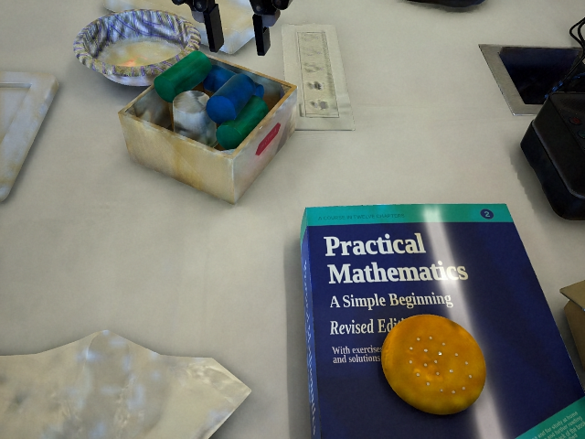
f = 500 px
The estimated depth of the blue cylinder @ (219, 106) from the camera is 0.47m.
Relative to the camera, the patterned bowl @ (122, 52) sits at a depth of 0.66m.
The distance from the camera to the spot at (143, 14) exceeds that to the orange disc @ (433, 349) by 0.32m.
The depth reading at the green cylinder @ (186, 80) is 0.51m.
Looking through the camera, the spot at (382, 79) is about 0.65m away.
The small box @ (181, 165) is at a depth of 0.49m.
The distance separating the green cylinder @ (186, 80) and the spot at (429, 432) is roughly 0.39m.
